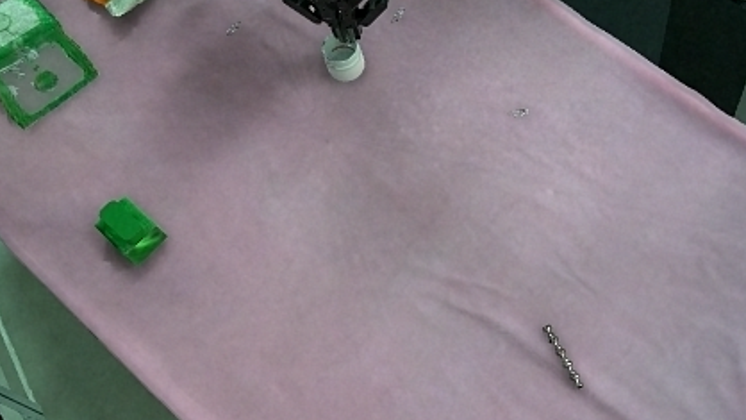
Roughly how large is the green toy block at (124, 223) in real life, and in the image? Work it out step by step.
Actual size ≈ 8.1 cm
Edges: (105, 204), (152, 251)
Apparent size = √((152 − 105)² + (251 − 204)²) = 66 px
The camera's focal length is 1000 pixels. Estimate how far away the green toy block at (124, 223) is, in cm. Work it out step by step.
Depth = focal length × actual size ÷ apparent size = 1000 × 8.1 ÷ 66 = 122.7 cm
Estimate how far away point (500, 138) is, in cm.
125.8
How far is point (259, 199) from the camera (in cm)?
127.1
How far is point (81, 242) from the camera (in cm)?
128.3
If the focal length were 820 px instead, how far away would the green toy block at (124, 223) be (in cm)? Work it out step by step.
Depth = focal length × actual size ÷ apparent size = 820 × 8.1 ÷ 66 = 100.6 cm
